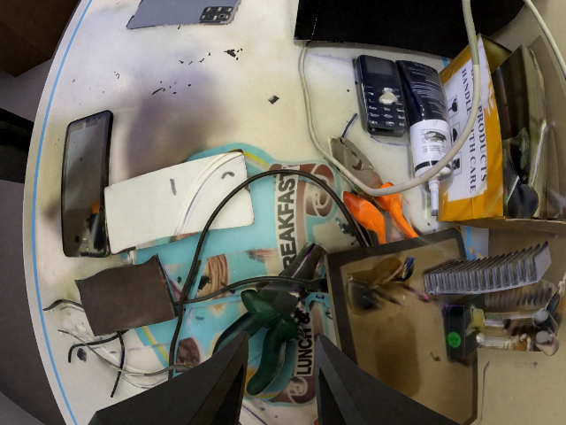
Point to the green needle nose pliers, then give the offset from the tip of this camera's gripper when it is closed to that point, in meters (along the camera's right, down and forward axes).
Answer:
(271, 307), offset (-0.009, 0.026, 0.113)

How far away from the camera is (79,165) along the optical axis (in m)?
0.229

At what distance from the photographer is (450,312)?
18.0 cm

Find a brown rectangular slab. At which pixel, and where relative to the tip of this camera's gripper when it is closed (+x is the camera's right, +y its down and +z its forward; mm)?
[113,290], offset (-175, 24, 116)

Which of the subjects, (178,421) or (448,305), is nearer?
(178,421)

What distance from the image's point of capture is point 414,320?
17.4 centimetres

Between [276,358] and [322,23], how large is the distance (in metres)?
0.318

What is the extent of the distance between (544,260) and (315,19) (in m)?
0.264

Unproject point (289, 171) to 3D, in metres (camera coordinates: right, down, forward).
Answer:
(0.006, -0.037, 0.230)

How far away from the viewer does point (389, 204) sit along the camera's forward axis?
215 millimetres

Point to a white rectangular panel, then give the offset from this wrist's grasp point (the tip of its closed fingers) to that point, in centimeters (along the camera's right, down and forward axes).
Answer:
(164,208), offset (-11.2, -6.1, 12.6)

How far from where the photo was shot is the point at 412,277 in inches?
7.24

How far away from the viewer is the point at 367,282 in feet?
0.571

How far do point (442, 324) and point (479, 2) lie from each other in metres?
0.303

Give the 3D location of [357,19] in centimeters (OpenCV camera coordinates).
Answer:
(7.2, -18.6, 19.2)

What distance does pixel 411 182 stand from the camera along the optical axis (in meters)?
0.145

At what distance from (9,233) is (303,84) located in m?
1.880

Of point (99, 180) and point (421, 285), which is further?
point (99, 180)

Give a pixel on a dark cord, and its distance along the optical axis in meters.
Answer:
(322,184), 0.230 meters

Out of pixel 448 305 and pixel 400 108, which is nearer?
pixel 448 305

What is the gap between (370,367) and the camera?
0.519 ft
